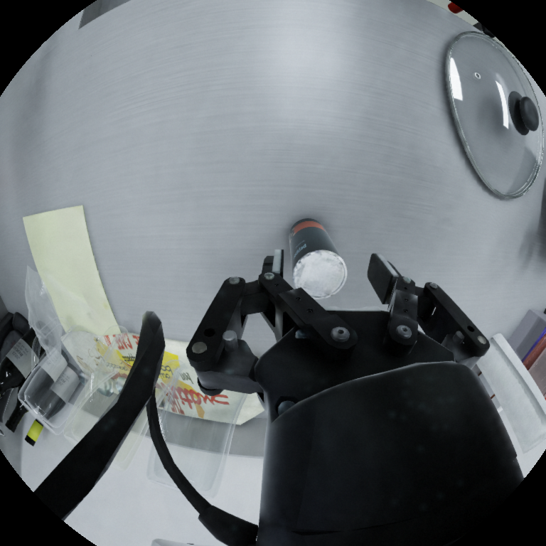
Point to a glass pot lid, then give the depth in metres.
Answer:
(486, 143), 0.143 metres

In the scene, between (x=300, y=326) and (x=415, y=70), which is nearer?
(x=300, y=326)

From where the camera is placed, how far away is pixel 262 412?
42.5 centimetres

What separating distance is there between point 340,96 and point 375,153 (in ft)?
0.221

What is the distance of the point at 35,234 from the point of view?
0.235 meters

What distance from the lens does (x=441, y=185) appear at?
19.5cm

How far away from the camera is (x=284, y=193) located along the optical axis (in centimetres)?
21.4

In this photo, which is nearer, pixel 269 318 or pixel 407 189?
pixel 269 318

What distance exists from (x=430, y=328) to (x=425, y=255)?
17.7 centimetres

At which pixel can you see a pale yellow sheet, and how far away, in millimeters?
(77, 271), 267 millimeters

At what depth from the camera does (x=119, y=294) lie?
11.24 inches

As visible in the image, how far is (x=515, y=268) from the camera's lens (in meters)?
0.236

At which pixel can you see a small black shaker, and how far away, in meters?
[322, 269], 0.157 meters

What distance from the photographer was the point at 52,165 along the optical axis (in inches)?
7.29

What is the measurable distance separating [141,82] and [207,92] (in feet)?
0.286

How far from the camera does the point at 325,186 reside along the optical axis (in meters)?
0.209

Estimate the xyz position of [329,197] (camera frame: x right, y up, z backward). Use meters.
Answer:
(0.057, 0.077, -0.214)

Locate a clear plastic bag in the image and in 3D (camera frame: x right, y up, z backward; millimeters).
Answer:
[44, 313], at (-467, -82, -281)

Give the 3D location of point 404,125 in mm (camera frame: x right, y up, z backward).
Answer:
(137, 154, -169)

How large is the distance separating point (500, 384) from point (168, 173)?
2.209 feet
